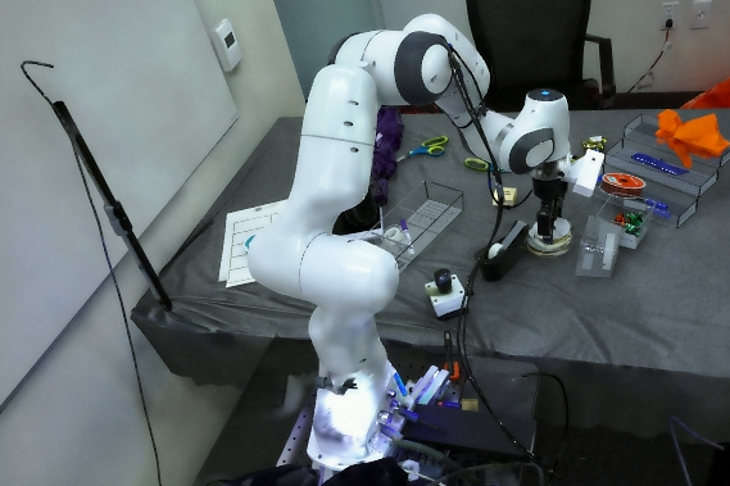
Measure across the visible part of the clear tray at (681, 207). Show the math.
Actual span ≈ 27.4 cm
Edges: (608, 150), (719, 190)
Span in the image = sqrt((719 - 608)^2 + (190 - 150)^2) = 118 px
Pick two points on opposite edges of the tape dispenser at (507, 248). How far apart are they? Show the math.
Actual span ≈ 16.2 cm
Edges: (481, 278), (529, 225)
Span in the image = sqrt((529 - 481)^2 + (278 - 225)^2) = 72 px
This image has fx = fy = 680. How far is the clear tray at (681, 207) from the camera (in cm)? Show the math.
Distance from the camera = focal length * actual span / span in the image = 680 * 27.4 / 118 = 157.9 cm
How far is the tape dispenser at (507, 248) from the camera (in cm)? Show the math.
Distance from the camera = focal length * actual span / span in the image = 680 * 16.2 / 72 = 153.0 cm
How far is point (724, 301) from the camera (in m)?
1.355
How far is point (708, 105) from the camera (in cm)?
254.4
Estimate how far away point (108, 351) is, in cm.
164.3
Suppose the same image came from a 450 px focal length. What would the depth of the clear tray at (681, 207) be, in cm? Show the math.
Distance from the camera = focal length * actual span / span in the image = 450 * 27.4 / 118 = 104.5 cm
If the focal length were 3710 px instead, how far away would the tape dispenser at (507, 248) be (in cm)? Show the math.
Distance from the camera = focal length * actual span / span in the image = 3710 * 16.2 / 72 = 834.8 cm
